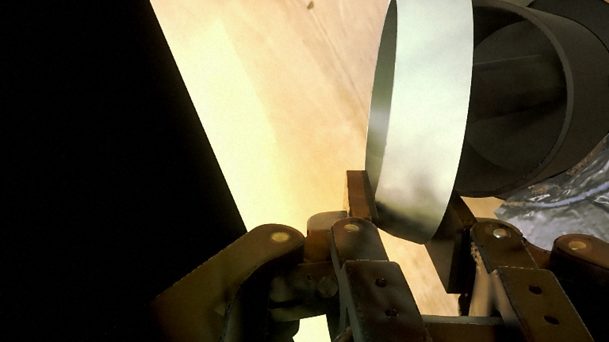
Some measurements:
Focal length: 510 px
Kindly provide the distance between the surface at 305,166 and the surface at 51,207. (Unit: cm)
They're about 38.2 cm apart.
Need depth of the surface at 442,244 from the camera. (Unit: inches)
That's 5.8 in.
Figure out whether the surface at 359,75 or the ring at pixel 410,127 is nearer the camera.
Going with the ring at pixel 410,127.
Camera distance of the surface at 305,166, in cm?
The surface at 305,166 sits about 36.1 cm away.
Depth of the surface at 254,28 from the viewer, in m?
0.380 m.
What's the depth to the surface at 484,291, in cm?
I'd say 11.2 cm.
